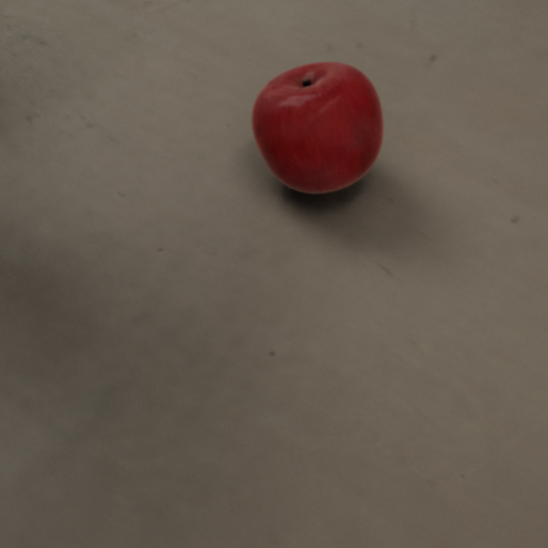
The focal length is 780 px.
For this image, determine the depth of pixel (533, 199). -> 20.4 inches
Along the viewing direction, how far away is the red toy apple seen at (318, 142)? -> 17.3 inches
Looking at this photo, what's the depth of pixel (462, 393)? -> 16.0 inches
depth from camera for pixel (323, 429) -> 15.1 inches
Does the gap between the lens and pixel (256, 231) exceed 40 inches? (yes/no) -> no
